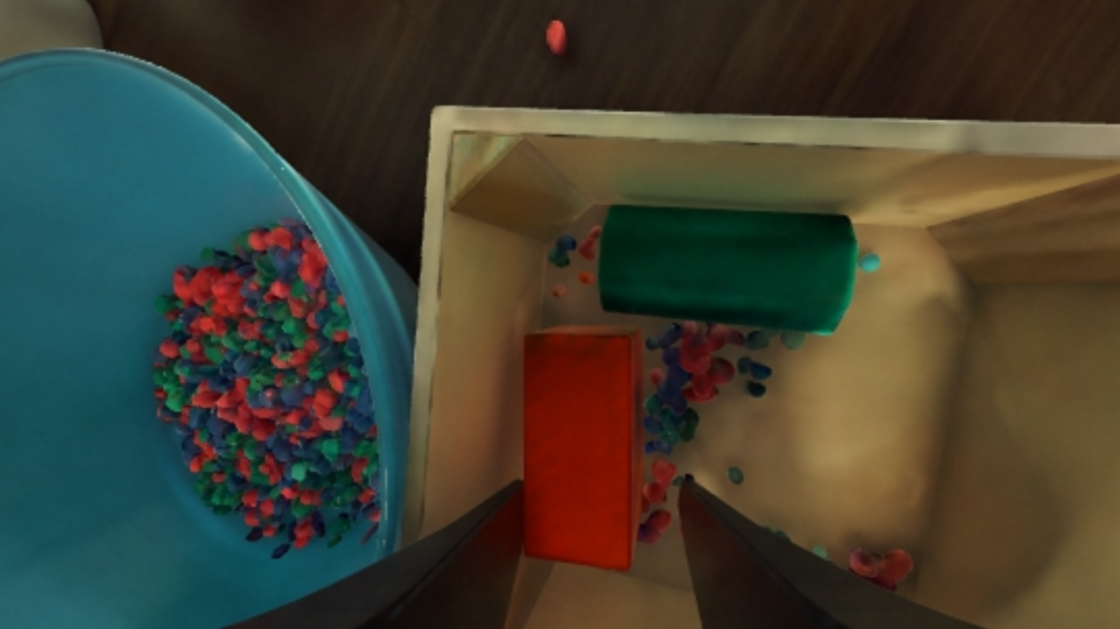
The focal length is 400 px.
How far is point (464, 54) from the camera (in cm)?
13.9
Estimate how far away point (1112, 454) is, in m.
0.070
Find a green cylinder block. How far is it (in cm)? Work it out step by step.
Location: (661, 253)
Edge pixels: (600, 251), (854, 276)
Apparent span = sqrt((854 - 600)**2 + (276 - 251)**2) = 255 px
True span ~ 5.9 cm
Depth = focal length * true span / apparent span = 400 * 5.9 / 255 = 9.3 cm
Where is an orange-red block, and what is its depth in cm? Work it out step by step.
Location: (605, 468)
Edge pixels: (583, 326), (583, 564)
Apparent span = 564 - 326 = 238 px
True span ~ 6.1 cm
Depth = focal length * true span / apparent span = 400 * 6.1 / 238 = 10.3 cm
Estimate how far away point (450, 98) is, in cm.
14.1
